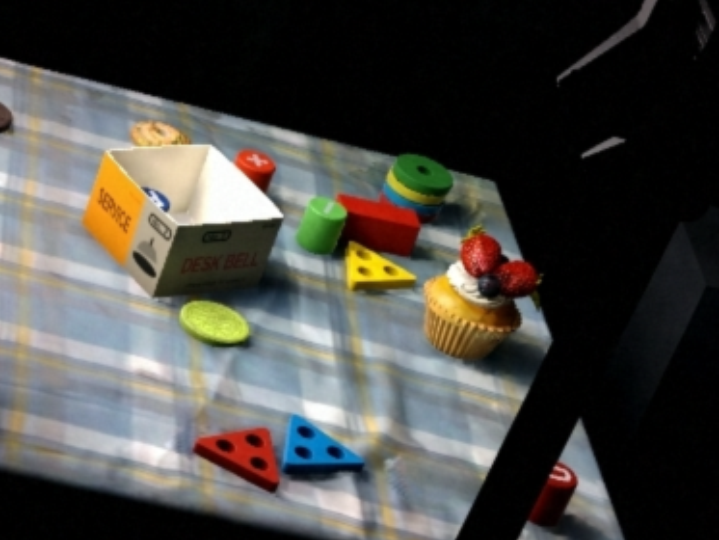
d(the red triangle near <261, 461>, the open box near <184, 245>): 0.18 m
the open box near <184, 245> z-depth: 1.52 m
range to the yellow triangle near <378, 274>: 1.64 m
shallower of the green cylinder near <309, 236> and the red triangle near <261, 461>: the red triangle
the spot at pixel <4, 446> depth: 1.34 m
